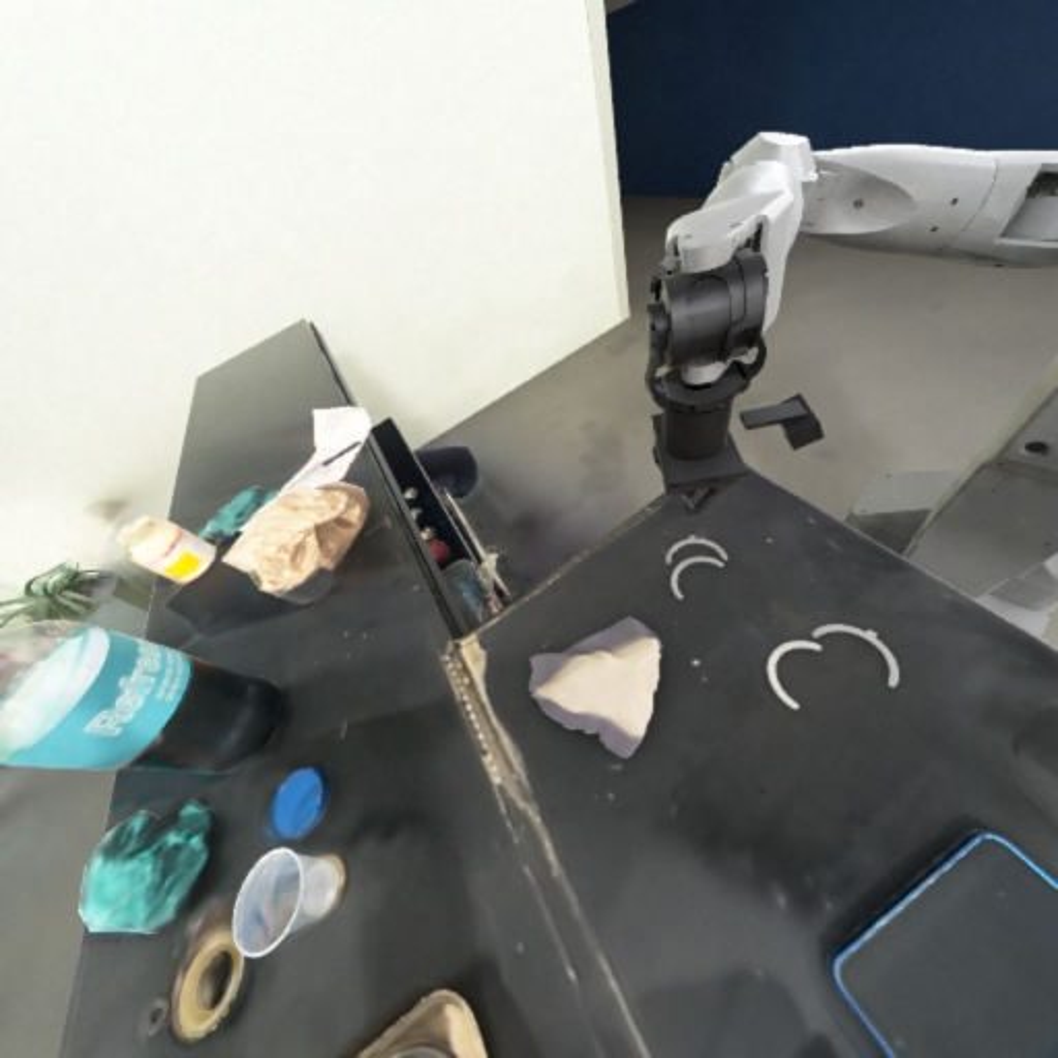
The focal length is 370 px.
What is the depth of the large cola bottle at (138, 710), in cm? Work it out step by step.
Actual span ≈ 12.6 cm
Endpoints: (136, 768), (141, 638)
Apparent span = √((141 - 136)² + (768 - 638)²) = 130 px
Depth = focal length · actual span / apparent span = 370 · 12.6 / 130 = 35.9 cm
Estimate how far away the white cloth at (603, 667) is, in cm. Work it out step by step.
Actual span ≈ 13.9 cm
Endpoints: (570, 729), (630, 618)
Apparent span = √((630 - 570)² + (729 - 618)²) = 126 px
Depth = focal length · actual span / apparent span = 370 · 13.9 / 126 = 40.8 cm
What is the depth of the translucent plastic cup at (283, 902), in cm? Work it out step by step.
Actual span ≈ 6.8 cm
Endpoints: (256, 864), (301, 927)
Apparent span = √((301 - 256)² + (927 - 864)²) = 77 px
Depth = focal length · actual span / apparent span = 370 · 6.8 / 77 = 32.7 cm
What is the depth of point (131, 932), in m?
0.40
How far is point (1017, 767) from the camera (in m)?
0.29
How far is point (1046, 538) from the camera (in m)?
0.73
